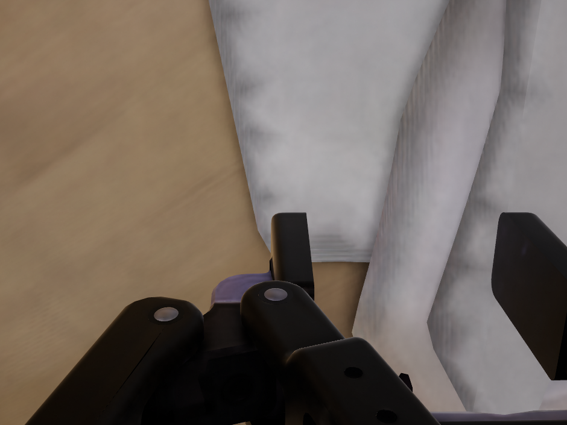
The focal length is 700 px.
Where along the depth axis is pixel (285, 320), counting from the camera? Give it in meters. 0.112 m
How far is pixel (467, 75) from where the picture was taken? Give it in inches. 7.1 in
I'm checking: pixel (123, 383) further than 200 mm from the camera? no
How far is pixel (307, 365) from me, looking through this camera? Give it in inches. 3.7 in
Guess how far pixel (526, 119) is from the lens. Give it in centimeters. 18.4 cm
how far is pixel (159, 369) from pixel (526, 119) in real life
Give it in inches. 4.9 in
